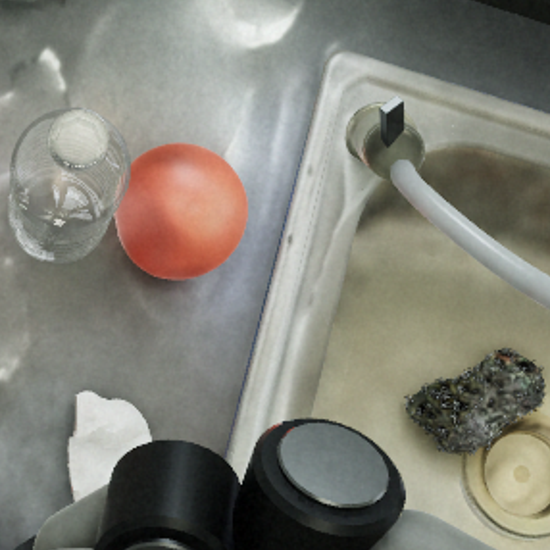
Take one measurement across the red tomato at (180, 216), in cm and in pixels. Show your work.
Physical size ≈ 8.1 cm
Endpoints: (160, 276), (205, 148)
Size in the image = √((205 - 160)² + (276 - 148)²) = 136 px
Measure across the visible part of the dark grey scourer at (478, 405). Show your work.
Physical size ≈ 10.0 cm
Endpoints: (426, 430), (541, 376)
Size in the image = √((541 - 426)² + (430 - 376)²) = 127 px
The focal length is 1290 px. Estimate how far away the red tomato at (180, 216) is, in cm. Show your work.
Depth = focal length × physical size / size in the image = 1290 × 8.1 / 136 = 76.8 cm
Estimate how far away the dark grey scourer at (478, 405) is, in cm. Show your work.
Depth = focal length × physical size / size in the image = 1290 × 10.0 / 127 = 101.6 cm
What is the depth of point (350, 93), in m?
0.847
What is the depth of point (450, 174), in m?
0.904
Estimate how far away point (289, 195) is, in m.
0.829
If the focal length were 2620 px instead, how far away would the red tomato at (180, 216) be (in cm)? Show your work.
Depth = focal length × physical size / size in the image = 2620 × 8.1 / 136 = 156.0 cm
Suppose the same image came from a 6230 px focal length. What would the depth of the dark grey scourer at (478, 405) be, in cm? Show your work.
Depth = focal length × physical size / size in the image = 6230 × 10.0 / 127 = 490.6 cm
